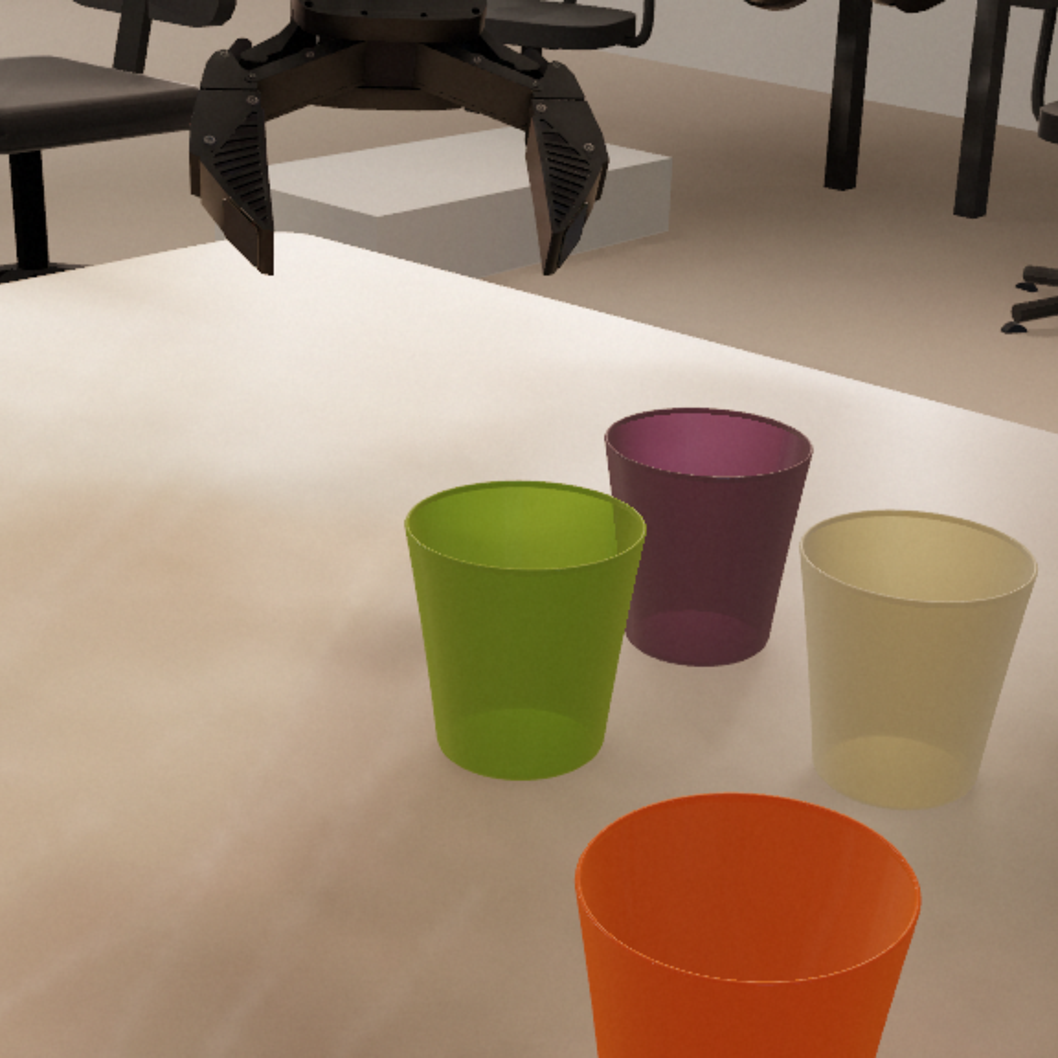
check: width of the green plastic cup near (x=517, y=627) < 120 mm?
Yes.
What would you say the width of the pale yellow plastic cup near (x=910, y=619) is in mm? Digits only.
67
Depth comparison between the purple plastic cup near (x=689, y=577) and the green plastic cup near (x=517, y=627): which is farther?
purple plastic cup
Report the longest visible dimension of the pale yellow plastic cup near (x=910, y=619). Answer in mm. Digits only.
107
